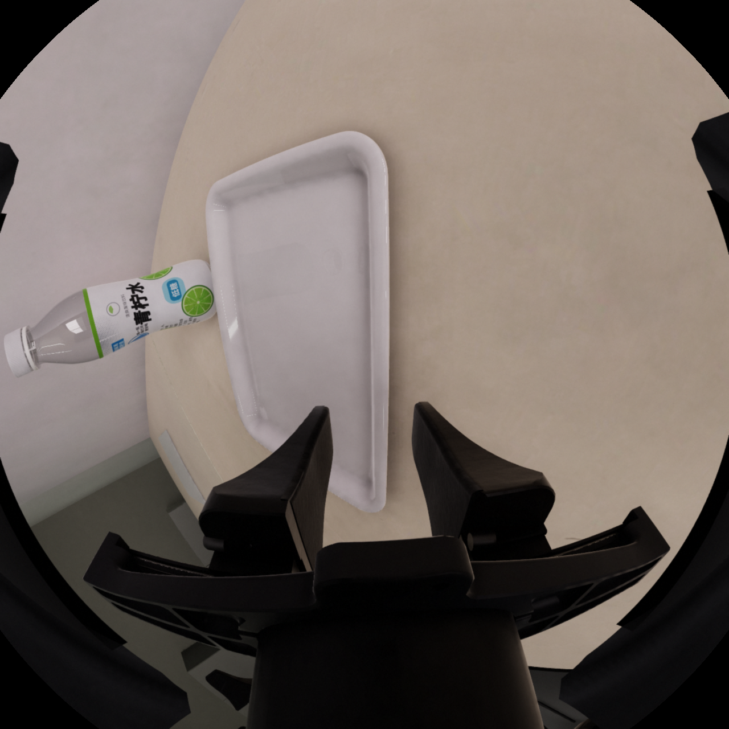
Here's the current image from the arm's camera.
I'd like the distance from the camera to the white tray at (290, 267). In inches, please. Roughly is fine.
Estimated at 8 in.
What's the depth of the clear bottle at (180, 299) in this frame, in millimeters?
The camera is 255 mm from the clear bottle at (180, 299).
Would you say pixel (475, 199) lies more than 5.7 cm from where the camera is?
Yes.
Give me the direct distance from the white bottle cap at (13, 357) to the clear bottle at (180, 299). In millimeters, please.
Looks like 174 mm.
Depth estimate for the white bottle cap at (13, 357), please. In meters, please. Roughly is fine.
Approximately 0.14 m.
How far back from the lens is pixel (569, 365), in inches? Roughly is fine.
About 5 in.
